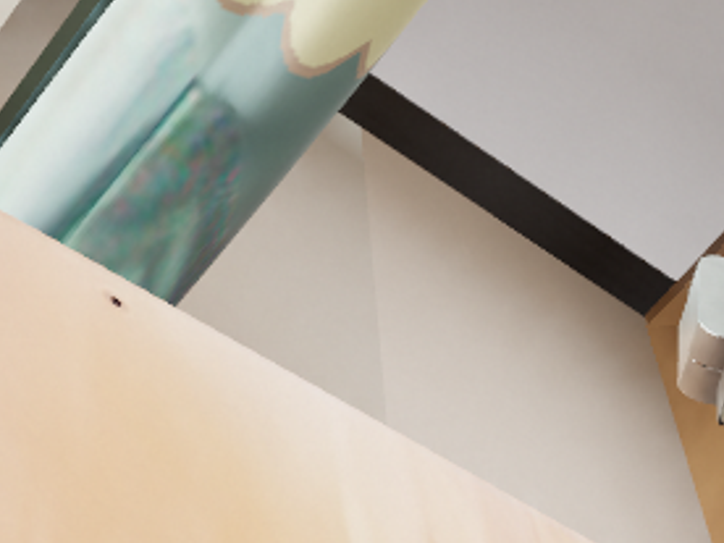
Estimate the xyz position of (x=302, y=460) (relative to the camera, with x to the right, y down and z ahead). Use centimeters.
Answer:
(-2.3, 7.3, 80.5)

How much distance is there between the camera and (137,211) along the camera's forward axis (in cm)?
147.0

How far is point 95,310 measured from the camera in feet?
2.593

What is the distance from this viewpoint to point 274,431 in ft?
2.651

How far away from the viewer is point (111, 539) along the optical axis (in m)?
0.682

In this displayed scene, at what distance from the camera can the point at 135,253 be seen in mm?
1467

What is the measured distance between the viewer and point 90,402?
738 mm

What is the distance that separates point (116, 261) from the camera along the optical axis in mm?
1474

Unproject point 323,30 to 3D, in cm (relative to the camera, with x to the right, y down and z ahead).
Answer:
(-2.5, -16.0, 139.3)

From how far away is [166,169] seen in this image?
1460 millimetres

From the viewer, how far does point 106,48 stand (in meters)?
1.445
